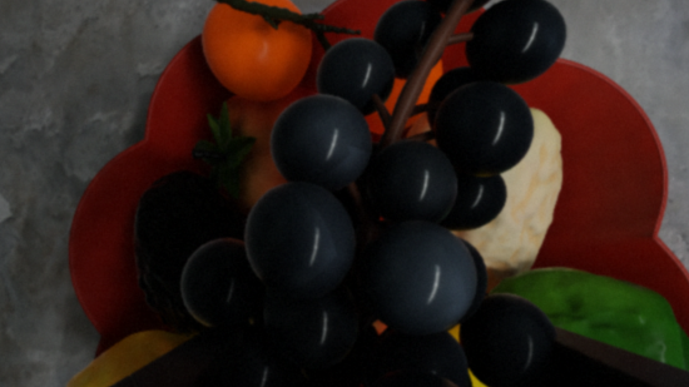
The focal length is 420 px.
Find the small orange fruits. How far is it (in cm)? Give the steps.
Position in the image: (277, 55)
Endpoints: (246, 98), (291, 1)
Span in pixels = √((291 − 246)² + (98 − 1)²) = 107 px
Real span ≈ 4.1 cm
Depth = focal length × real span / span in pixels = 420 × 4.1 / 107 = 16.1 cm
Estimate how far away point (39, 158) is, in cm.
24.5
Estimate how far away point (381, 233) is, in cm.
6.4
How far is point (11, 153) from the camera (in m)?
0.247
